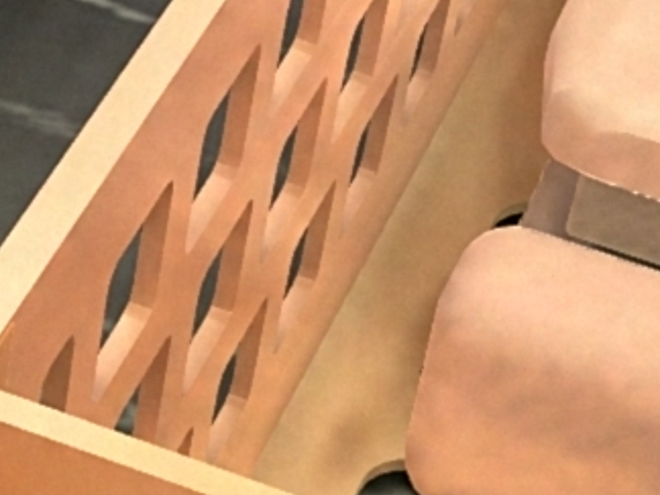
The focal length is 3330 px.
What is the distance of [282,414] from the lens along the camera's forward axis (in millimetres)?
346

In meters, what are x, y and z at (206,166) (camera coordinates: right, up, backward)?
(-0.014, 0.009, -0.384)

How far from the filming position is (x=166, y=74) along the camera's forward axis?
243 millimetres

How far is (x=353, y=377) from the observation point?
35.2 cm

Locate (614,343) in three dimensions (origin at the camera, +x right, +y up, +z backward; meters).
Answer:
(0.027, -0.009, -0.318)

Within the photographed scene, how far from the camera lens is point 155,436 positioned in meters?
0.284

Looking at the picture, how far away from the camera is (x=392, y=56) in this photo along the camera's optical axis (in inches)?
13.38

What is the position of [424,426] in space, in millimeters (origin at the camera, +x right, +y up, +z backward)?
(9, -18, -330)

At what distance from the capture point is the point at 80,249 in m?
0.235

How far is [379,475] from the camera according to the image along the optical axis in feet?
1.143

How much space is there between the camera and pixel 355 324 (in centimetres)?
35.9

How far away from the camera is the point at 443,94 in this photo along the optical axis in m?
0.384
